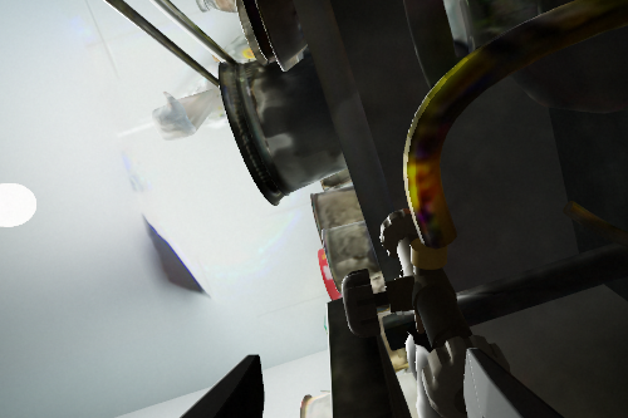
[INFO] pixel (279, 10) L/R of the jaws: left
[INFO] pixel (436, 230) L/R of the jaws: right
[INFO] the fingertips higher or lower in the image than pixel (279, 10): lower
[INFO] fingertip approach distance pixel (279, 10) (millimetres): 392
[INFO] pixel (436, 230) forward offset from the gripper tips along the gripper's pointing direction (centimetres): 8
